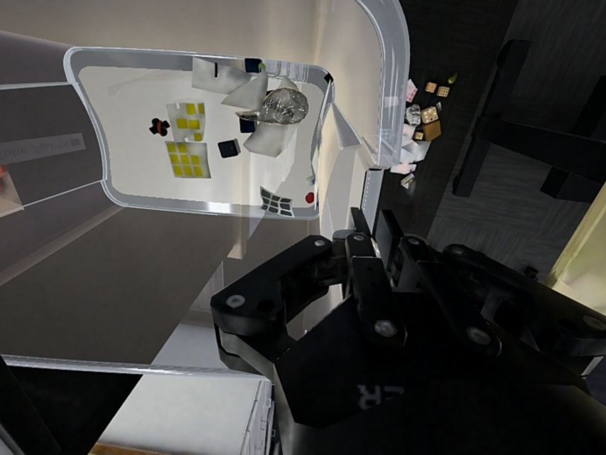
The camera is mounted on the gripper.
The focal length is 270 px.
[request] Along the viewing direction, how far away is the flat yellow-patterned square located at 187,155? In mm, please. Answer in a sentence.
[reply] The distance between the lens and the flat yellow-patterned square located at 187,155 is 438 millimetres.
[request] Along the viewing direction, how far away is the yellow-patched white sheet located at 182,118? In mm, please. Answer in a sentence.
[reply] The distance between the lens and the yellow-patched white sheet located at 182,118 is 410 millimetres.
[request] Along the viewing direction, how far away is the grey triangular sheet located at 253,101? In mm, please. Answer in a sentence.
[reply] The distance between the lens and the grey triangular sheet located at 253,101 is 367 millimetres.
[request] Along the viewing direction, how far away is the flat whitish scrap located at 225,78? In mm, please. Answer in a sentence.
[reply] The distance between the lens and the flat whitish scrap located at 225,78 is 377 millimetres.
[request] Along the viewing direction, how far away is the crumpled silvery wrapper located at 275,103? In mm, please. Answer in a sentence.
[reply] The distance between the lens and the crumpled silvery wrapper located at 275,103 is 366 millimetres.
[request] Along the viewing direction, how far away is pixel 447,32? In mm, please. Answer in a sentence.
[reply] The distance between the lens and pixel 447,32 is 1014 millimetres.
